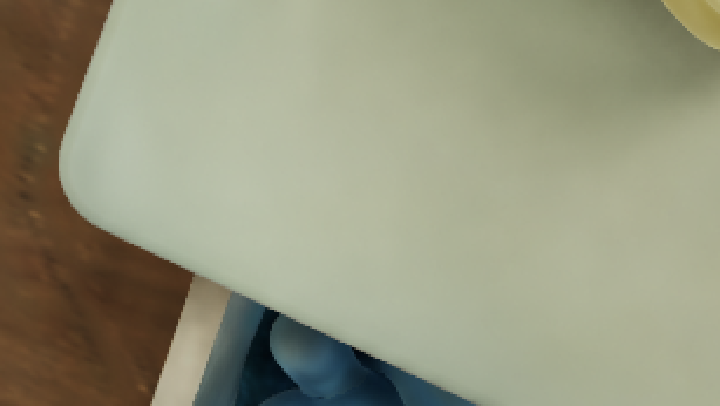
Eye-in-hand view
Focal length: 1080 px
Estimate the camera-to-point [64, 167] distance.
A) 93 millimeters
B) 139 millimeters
B)

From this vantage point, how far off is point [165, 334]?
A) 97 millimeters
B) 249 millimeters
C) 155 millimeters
B)

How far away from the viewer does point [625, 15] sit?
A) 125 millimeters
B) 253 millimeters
A)

